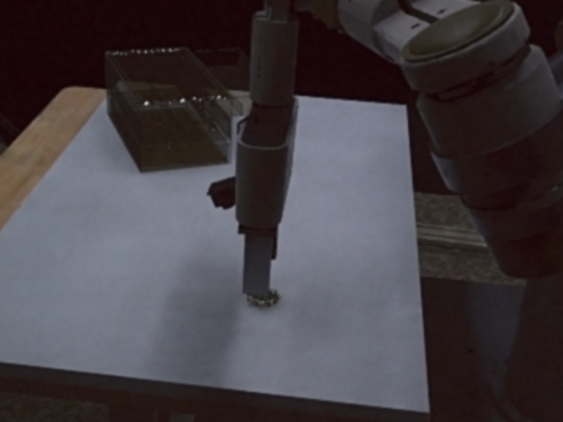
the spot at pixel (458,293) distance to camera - 141 cm.
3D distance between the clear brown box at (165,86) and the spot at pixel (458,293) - 56 cm.
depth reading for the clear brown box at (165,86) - 125 cm.
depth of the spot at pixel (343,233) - 111 cm.
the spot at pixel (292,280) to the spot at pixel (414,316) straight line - 14 cm.
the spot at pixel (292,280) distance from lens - 100 cm.
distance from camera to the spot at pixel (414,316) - 95 cm.
